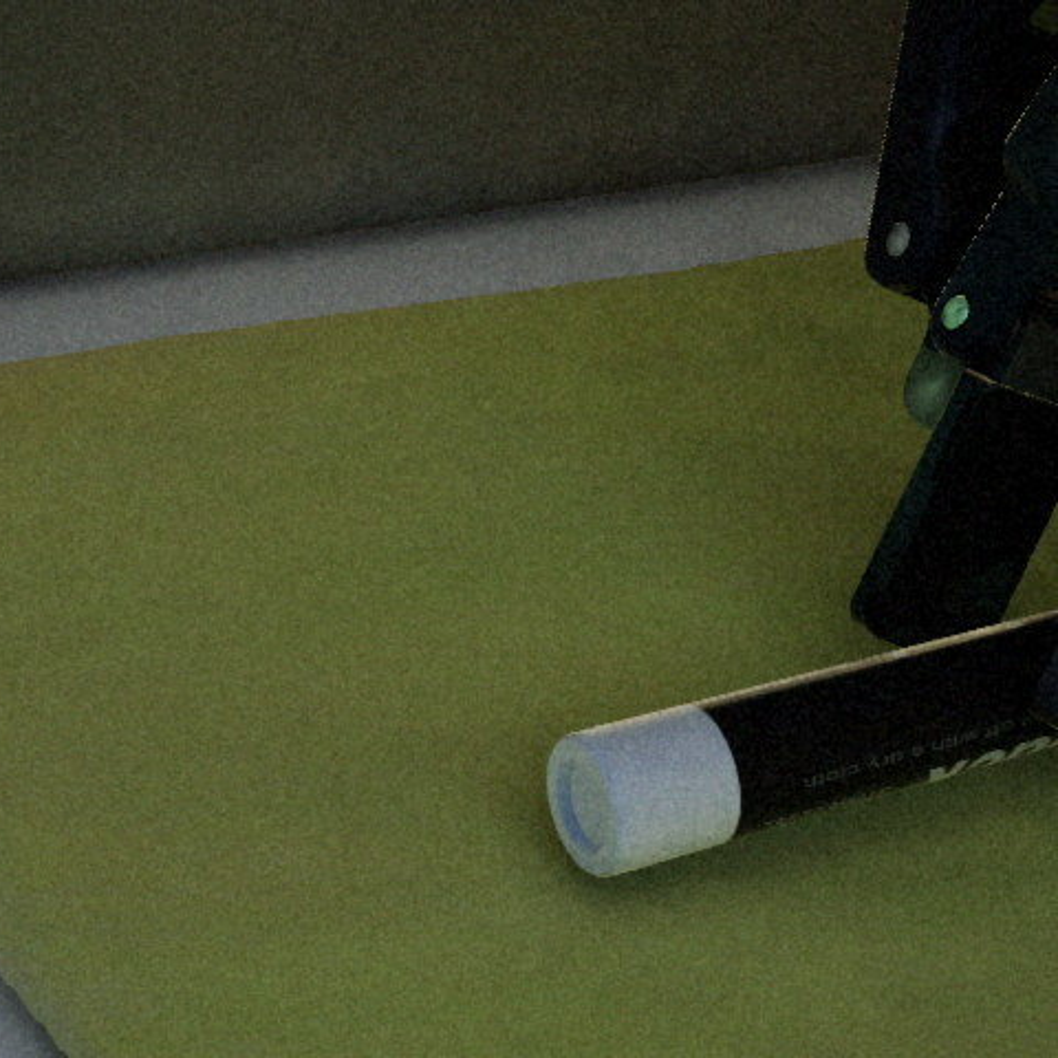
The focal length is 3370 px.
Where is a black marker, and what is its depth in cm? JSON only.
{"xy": [957, 697], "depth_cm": 43.4}
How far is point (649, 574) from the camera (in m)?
0.519
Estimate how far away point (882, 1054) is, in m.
0.387
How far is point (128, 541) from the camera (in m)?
0.539
